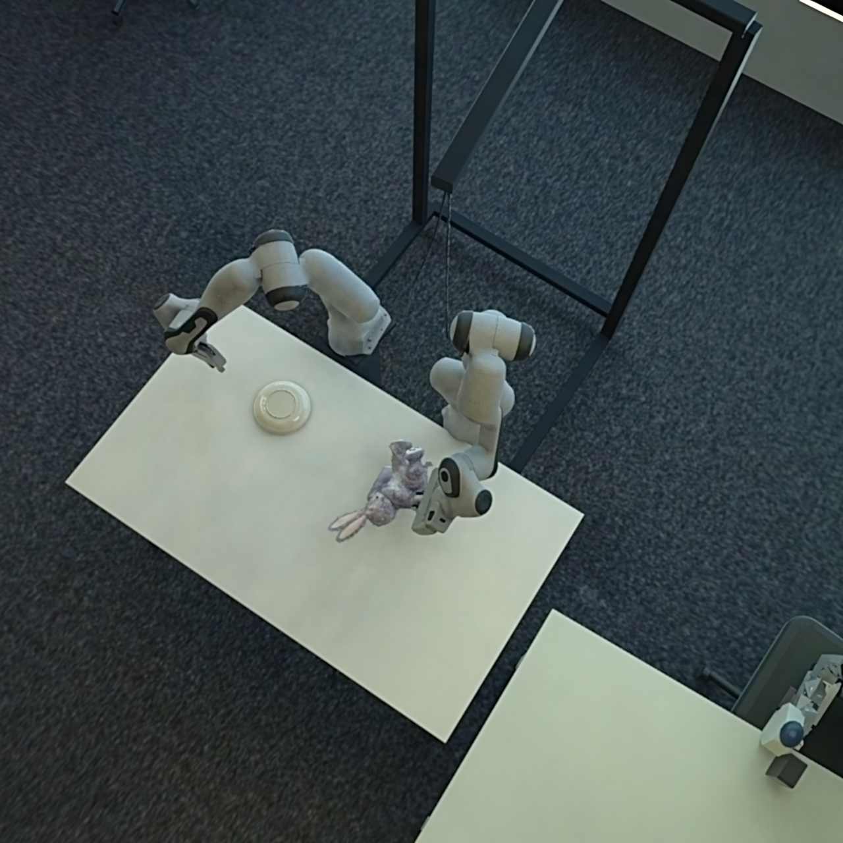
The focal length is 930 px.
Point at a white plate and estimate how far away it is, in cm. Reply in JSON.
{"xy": [277, 417], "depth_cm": 294.7}
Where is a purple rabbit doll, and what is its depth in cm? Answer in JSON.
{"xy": [386, 504], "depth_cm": 273.2}
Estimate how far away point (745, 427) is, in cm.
380.5
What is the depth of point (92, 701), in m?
3.38
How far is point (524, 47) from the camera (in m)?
2.18
